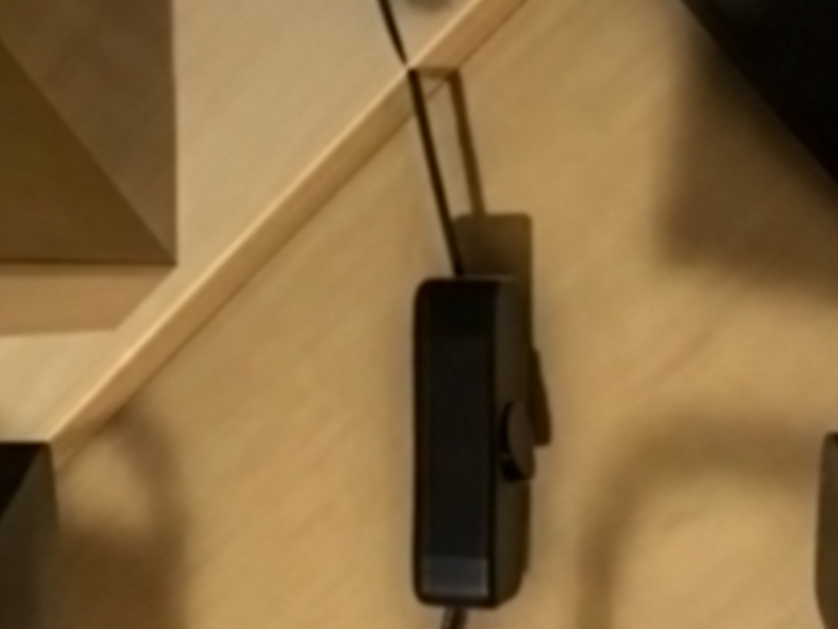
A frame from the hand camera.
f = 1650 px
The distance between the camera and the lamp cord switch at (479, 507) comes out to 0.284 m.
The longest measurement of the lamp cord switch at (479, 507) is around 0.058 m.
